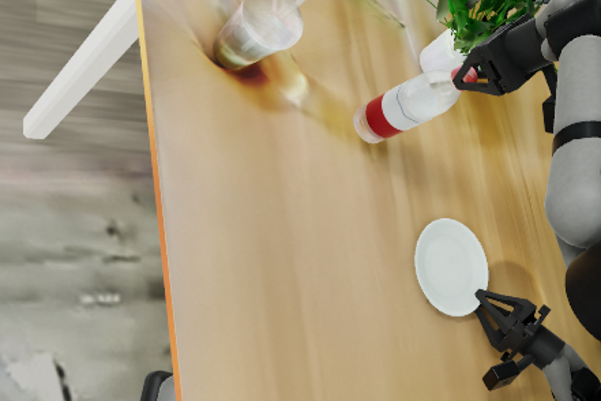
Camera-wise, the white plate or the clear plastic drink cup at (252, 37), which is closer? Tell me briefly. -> Should be the clear plastic drink cup.
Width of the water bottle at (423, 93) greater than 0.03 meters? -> yes
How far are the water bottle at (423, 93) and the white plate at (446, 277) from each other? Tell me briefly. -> 0.339 meters or so.
